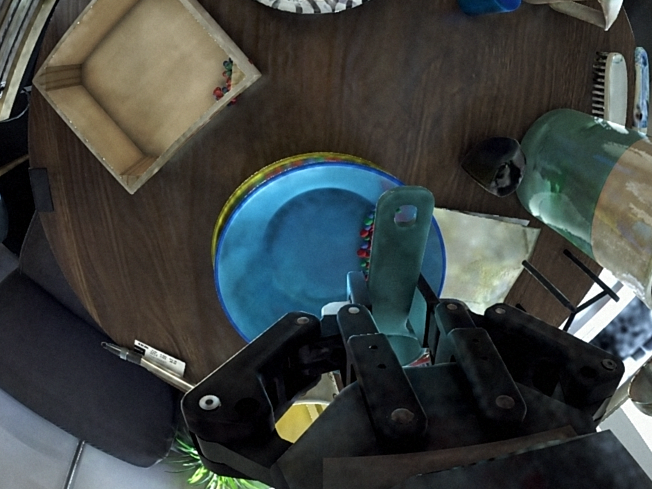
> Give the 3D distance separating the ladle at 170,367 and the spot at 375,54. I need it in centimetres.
In the real scene, the ladle at 170,367 and the spot at 375,54 are separated by 43.1 centimetres, point to point.
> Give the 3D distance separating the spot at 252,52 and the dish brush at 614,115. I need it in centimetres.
In the real scene, the spot at 252,52 and the dish brush at 614,115 are separated by 38.7 centimetres, point to point.
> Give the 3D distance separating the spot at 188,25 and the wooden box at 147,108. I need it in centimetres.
In the real scene, the spot at 188,25 and the wooden box at 147,108 are separated by 7.9 centimetres, point to point.
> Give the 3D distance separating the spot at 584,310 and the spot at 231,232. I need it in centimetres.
In the real scene, the spot at 584,310 and the spot at 231,232 are separated by 94.6 centimetres, point to point.
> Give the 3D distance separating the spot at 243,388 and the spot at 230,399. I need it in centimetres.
In the real scene, the spot at 243,388 and the spot at 230,399 are separated by 0.5 centimetres, point to point.
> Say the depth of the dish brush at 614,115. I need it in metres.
Seen from the camera, the dish brush at 614,115 lies at a depth of 0.283 metres.
